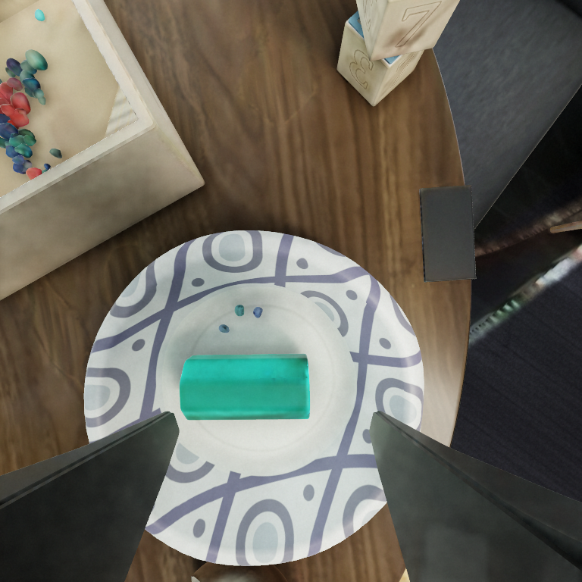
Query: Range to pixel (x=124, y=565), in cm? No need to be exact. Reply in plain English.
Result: The z-distance from the camera to pixel (x=124, y=565) is 8 centimetres.
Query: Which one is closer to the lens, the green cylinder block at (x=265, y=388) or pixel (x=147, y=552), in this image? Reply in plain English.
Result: For the green cylinder block at (x=265, y=388) versus pixel (x=147, y=552), closer to the camera is the green cylinder block at (x=265, y=388).
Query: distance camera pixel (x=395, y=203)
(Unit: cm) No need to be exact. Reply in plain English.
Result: From where the picture was taken, pixel (x=395, y=203) is about 17 centimetres away.
